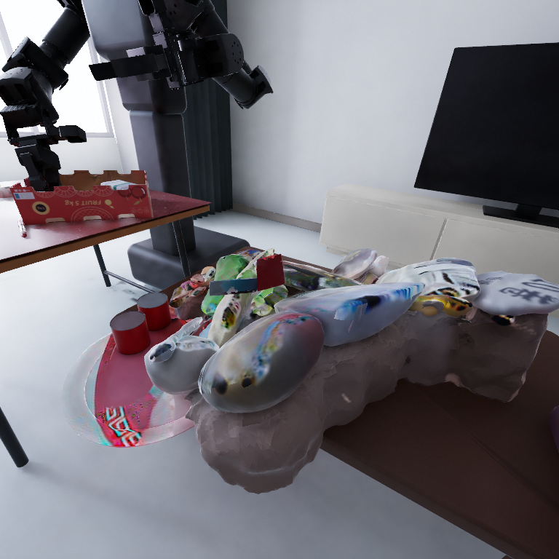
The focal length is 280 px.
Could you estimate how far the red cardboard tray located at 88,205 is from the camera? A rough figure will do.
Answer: 0.7 meters
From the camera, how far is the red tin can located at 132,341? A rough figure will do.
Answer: 0.6 meters
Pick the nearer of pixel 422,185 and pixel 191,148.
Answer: pixel 422,185
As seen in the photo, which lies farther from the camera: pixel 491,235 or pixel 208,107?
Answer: pixel 208,107
